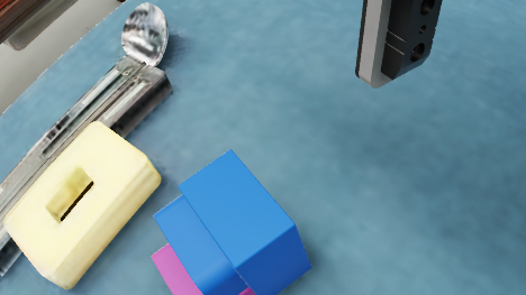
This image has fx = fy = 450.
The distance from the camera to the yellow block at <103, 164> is 296 mm.
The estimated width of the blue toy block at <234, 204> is 57 mm.
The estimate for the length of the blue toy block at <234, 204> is 84 mm.
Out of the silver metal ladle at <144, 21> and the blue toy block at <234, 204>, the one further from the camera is the silver metal ladle.
